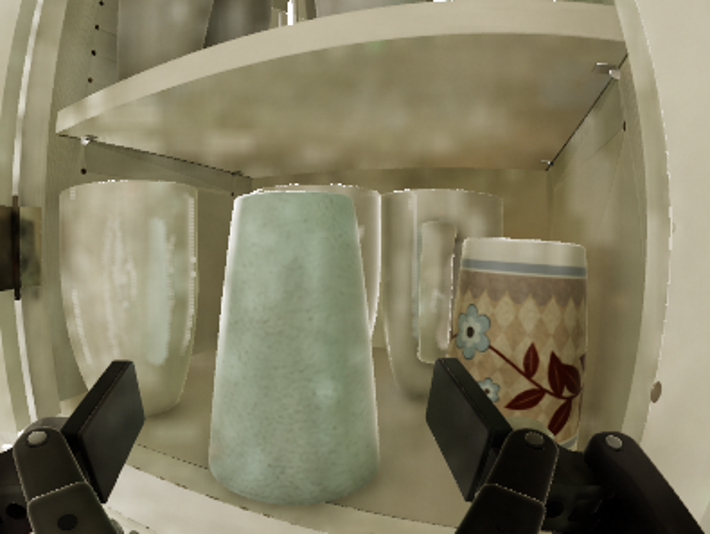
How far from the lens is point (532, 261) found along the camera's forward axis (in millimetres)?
183

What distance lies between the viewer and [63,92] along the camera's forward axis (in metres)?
0.229

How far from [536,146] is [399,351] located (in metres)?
0.199

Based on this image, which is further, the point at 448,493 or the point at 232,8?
the point at 232,8

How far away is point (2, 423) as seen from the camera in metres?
0.165

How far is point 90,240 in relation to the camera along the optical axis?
0.196 meters

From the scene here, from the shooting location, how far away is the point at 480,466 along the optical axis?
0.082 meters

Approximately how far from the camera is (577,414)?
0.618 feet

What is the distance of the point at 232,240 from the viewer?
172mm

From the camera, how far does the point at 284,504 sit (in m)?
0.150

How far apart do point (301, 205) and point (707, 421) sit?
168mm

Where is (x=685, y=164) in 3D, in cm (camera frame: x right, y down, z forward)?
(10.0, -3.4, 9.5)

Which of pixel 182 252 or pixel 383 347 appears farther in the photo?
pixel 383 347

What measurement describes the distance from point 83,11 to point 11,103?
125 millimetres

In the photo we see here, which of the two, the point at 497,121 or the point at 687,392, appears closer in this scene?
the point at 687,392

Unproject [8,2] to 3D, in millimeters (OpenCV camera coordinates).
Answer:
(-202, -180, 155)

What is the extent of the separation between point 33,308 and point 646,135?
314mm
